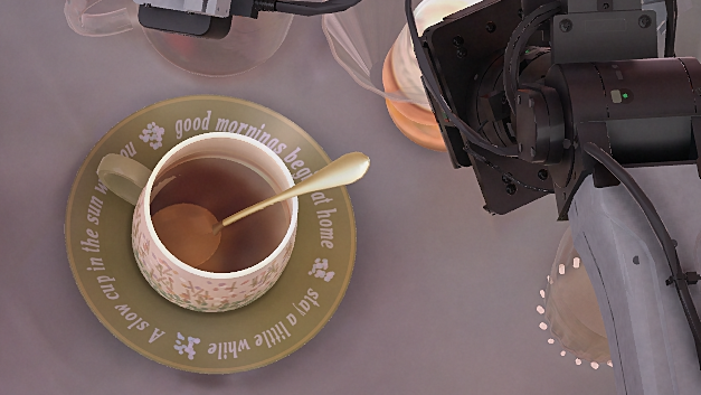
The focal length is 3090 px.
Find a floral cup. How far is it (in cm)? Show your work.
Position in the image: (219, 260)
Edge pixels: (187, 139), (224, 310)
Size in the image = sqrt((224 - 187)**2 + (310 - 139)**2) = 175 px
Real size ~ 10.0 cm
Distance from the camera = focal length * real size / size in the image = 3090 * 10.0 / 175 = 176.6 cm
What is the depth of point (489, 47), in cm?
156.0
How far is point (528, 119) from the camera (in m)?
1.408
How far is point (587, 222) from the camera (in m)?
1.382
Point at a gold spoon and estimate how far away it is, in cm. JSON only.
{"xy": [356, 161], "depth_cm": 171.6}
